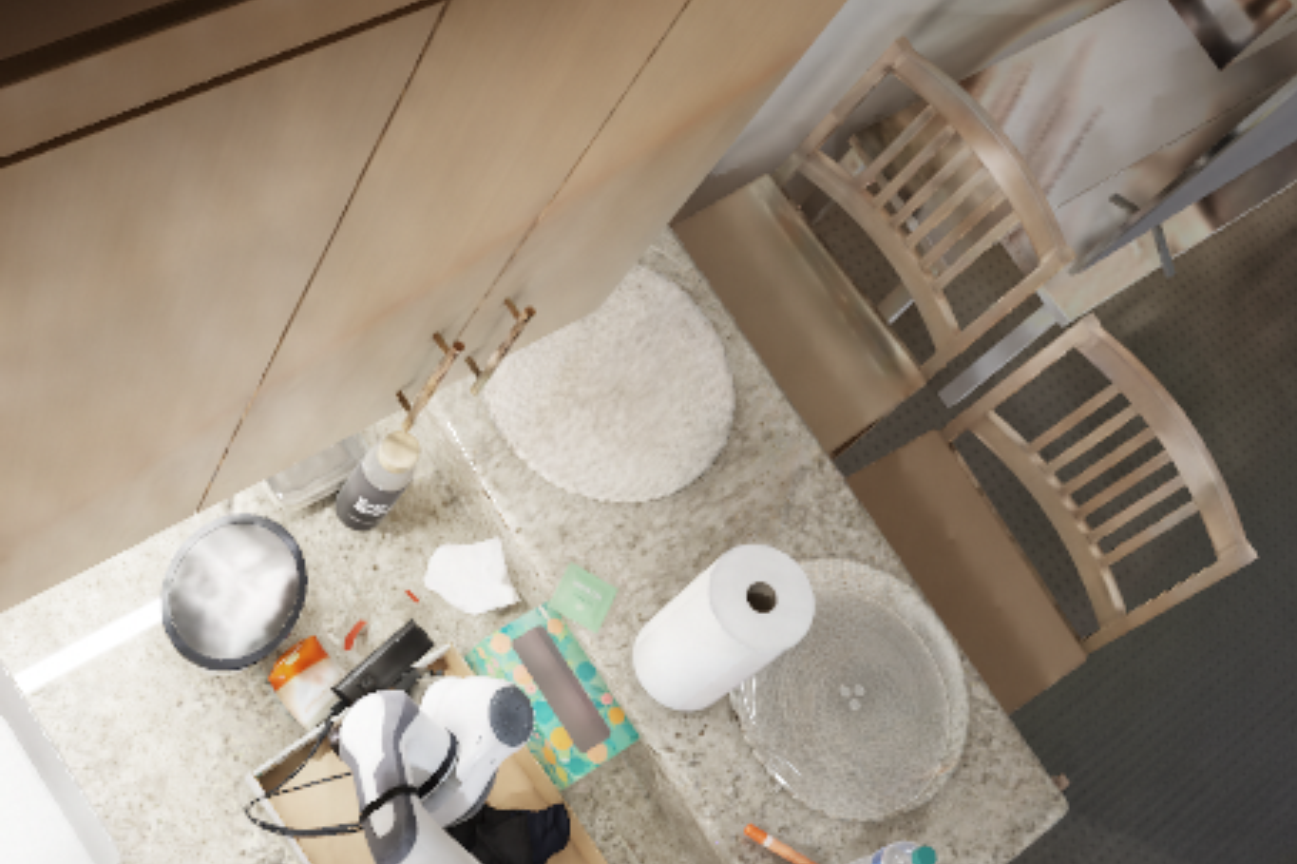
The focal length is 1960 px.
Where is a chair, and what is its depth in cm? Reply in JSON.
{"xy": [953, 543], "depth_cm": 331.9}
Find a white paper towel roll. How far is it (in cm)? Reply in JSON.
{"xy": [677, 648], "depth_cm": 252.0}
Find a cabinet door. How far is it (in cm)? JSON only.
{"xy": [175, 335], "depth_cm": 148.1}
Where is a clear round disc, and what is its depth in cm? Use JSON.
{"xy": [819, 708], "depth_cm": 270.3}
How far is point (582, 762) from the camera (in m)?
2.60
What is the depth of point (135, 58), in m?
1.06
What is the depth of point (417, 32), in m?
1.25
